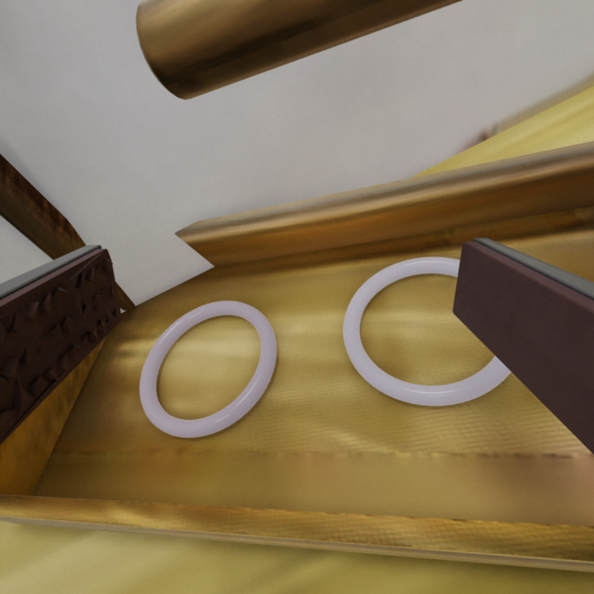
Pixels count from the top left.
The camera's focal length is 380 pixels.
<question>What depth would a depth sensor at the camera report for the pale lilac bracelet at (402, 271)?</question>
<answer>17.9 cm</answer>
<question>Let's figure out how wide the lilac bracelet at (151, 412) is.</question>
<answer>7.0 cm</answer>
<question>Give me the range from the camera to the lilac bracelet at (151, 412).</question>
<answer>17.2 cm</answer>
